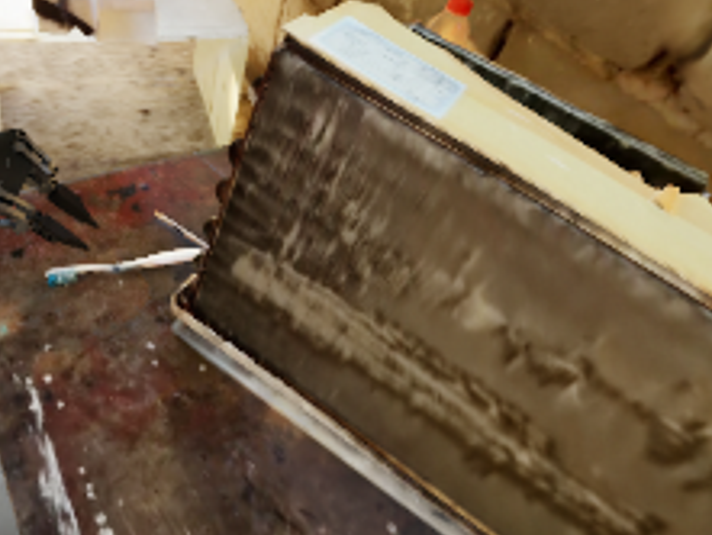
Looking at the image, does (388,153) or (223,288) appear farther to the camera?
(223,288)

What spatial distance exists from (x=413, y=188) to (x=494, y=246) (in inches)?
2.16

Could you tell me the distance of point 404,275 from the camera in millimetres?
361

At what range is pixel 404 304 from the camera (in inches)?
14.78

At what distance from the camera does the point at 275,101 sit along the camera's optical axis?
1.053 feet

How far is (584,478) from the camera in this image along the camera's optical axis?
0.40 m

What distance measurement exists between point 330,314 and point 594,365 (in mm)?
170

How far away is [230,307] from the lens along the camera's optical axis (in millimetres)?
465

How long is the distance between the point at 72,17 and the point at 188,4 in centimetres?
29.5

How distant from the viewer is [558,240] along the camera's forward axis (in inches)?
11.99

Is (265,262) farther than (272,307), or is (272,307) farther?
(272,307)

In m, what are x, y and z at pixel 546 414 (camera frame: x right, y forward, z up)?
(0.112, 0.379, -0.093)

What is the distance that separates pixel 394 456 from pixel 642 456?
0.19m

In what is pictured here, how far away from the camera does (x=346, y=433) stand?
481 mm

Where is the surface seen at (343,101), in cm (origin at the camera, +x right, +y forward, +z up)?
(-1.2, 30.4, 9.5)

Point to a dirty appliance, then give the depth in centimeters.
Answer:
(636, 398), 34.3 centimeters

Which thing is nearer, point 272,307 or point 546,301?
point 546,301

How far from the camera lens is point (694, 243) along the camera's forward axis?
322mm
